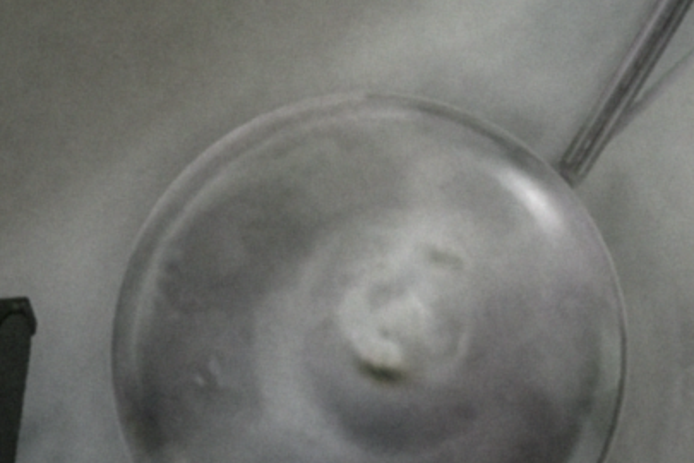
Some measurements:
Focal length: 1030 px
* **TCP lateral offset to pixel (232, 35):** left 21 millimeters
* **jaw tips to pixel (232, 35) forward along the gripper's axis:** 43 millimeters
